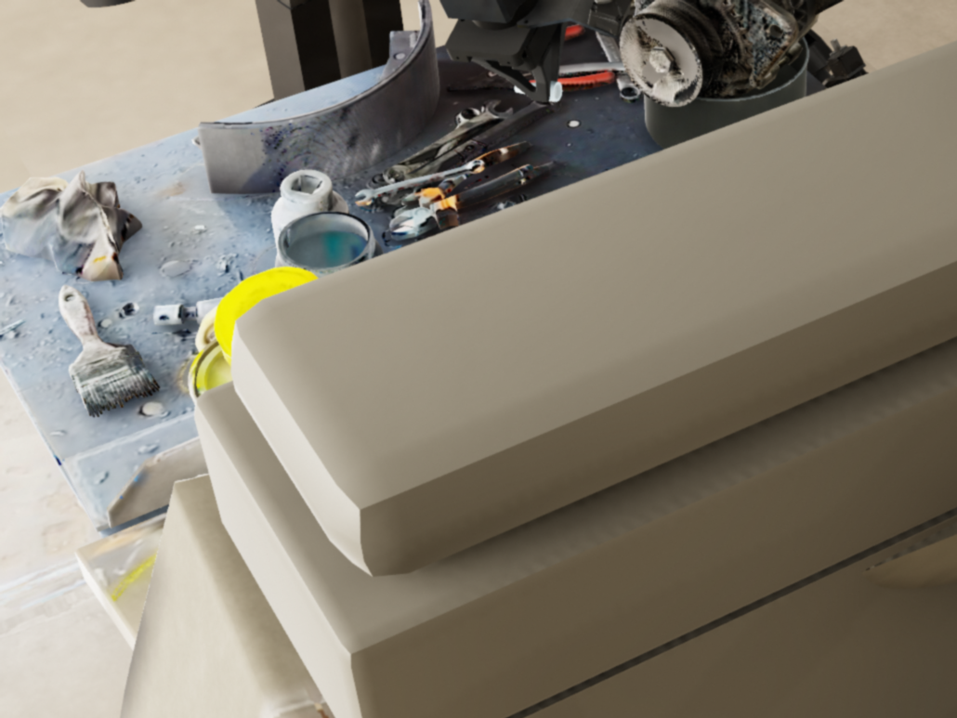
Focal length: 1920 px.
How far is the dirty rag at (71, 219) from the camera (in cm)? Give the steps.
Actual size ~ 10.9 cm
Opposite edges: (11, 196), (125, 241)
Size in the image = sqrt((125 - 11)**2 + (241 - 196)**2) = 123 px
Distance from the camera = focal length * actual size / size in the image = 1920 * 10.9 / 123 = 170.1 cm
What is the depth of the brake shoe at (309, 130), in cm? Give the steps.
Actual size ~ 23.4 cm
Opposite edges: (209, 187), (436, 60)
Size in the image = sqrt((436 - 209)**2 + (187 - 60)**2) = 260 px
Distance from the camera = focal length * actual size / size in the image = 1920 * 23.4 / 260 = 172.8 cm
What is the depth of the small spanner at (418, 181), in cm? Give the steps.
Actual size ~ 10.6 cm
Opposite edges: (366, 197), (483, 162)
Size in the image = sqrt((483 - 366)**2 + (197 - 162)**2) = 122 px
Distance from the camera = focal length * actual size / size in the image = 1920 * 10.6 / 122 = 166.8 cm
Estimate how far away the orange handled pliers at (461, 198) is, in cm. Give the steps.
Actual size ~ 12.9 cm
Opposite edges: (395, 217), (535, 179)
Size in the image = sqrt((535 - 395)**2 + (217 - 179)**2) = 145 px
Distance from the camera = focal length * actual size / size in the image = 1920 * 12.9 / 145 = 170.8 cm
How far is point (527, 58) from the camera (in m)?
1.459
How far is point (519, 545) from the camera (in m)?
0.808
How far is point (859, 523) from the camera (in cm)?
89.2
